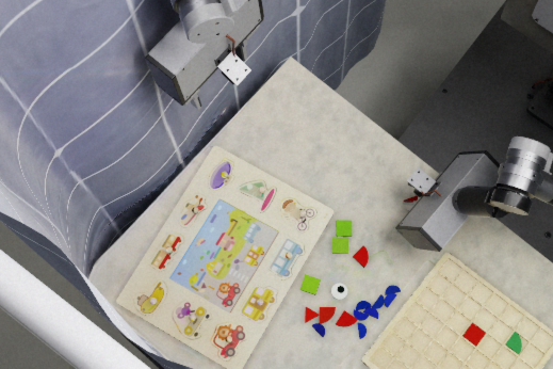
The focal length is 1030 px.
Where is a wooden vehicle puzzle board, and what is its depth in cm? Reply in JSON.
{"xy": [221, 253], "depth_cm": 159.7}
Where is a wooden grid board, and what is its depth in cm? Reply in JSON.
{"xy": [444, 287], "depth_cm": 158.9}
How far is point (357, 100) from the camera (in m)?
2.48
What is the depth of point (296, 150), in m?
1.66
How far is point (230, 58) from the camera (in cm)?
126.8
